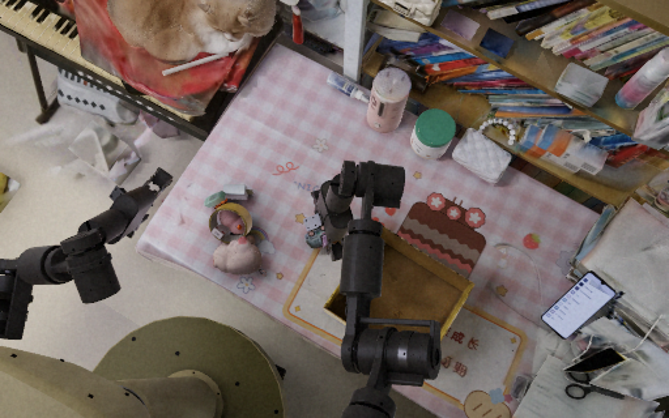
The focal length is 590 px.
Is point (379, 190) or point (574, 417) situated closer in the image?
point (379, 190)

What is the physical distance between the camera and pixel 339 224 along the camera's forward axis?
109.6cm

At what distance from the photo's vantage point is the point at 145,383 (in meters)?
1.12

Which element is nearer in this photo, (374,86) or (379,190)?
(379,190)

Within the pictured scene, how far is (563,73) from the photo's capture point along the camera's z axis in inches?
42.01

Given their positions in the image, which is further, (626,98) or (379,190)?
(626,98)

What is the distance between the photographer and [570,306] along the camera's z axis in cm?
126.4

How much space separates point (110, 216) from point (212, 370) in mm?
781

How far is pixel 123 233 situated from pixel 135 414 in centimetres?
37.5

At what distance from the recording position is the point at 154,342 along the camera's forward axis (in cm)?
164.4

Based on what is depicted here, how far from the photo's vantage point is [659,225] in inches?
49.43

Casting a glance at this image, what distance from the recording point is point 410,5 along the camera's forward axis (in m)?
1.08

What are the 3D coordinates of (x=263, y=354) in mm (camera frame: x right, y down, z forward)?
(-198, 404, 1640)

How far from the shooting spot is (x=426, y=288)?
132.4cm

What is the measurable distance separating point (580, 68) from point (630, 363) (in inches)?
24.84

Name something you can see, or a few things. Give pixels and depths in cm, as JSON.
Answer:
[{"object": "smartphone", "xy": [572, 302], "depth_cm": 125.9}, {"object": "shelf book", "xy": [528, 110], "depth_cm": 131.6}, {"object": "pink cylinder", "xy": [392, 96], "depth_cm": 127.7}]

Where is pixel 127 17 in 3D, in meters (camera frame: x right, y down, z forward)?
(-0.466, -0.430, 1.328)

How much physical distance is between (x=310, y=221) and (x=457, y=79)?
1.641ft
